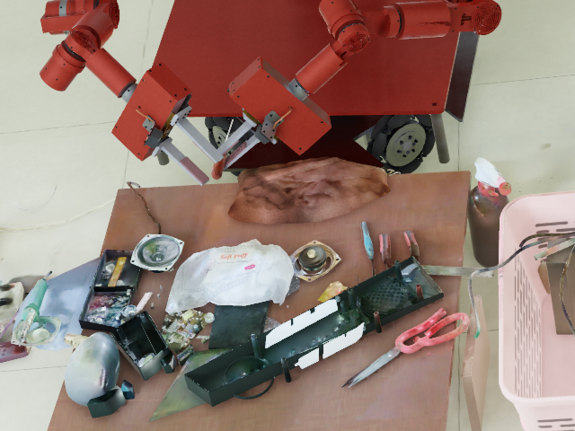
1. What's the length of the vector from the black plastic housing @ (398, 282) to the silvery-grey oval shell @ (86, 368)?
0.54 meters
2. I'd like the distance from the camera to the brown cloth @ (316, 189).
3.87 meters
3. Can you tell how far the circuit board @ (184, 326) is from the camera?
3.71 meters
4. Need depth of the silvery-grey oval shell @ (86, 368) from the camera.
3.59 meters
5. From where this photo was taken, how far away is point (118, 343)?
3.67 meters
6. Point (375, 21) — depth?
3.58 meters
